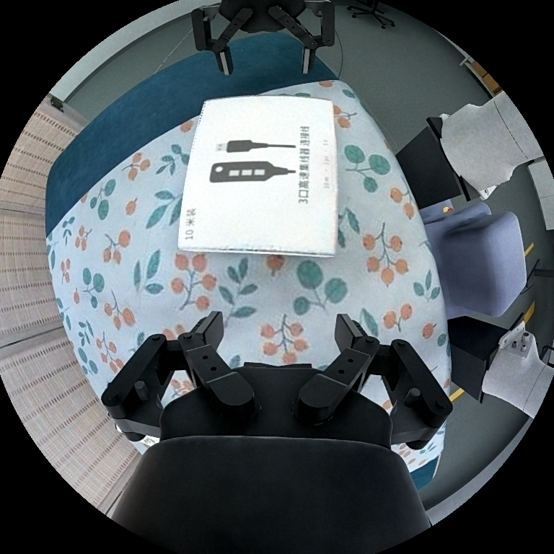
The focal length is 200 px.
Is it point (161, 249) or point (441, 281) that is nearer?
point (161, 249)

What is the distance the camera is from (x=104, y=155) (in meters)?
0.24

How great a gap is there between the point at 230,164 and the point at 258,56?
0.982 ft

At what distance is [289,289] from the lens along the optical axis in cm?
24.6

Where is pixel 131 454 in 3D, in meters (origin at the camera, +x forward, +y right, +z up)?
(0.338, -0.457, -0.556)

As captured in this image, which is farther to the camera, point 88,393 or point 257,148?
point 88,393

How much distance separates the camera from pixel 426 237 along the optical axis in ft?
0.78

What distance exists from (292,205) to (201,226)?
0.10 meters

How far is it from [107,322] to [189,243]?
23.6 cm

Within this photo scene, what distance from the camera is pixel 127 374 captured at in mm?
64

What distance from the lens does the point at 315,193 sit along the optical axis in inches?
7.47

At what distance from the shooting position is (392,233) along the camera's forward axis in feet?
0.78

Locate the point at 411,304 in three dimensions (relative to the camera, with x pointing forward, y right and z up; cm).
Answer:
(24.3, 19.2, -3.9)

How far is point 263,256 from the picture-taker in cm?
24.3

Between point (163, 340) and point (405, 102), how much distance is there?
185.1cm

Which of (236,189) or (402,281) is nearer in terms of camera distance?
(236,189)

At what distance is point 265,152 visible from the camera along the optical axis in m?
0.19
